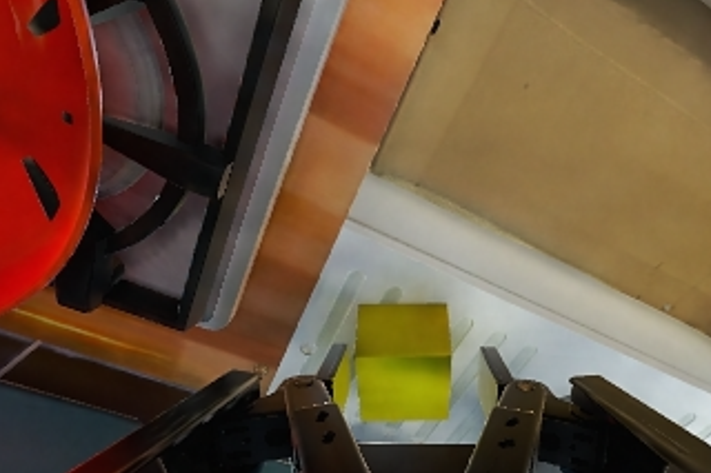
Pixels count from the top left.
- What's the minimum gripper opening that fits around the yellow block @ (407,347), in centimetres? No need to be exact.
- 4 cm
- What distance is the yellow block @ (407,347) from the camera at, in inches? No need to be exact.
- 7 in
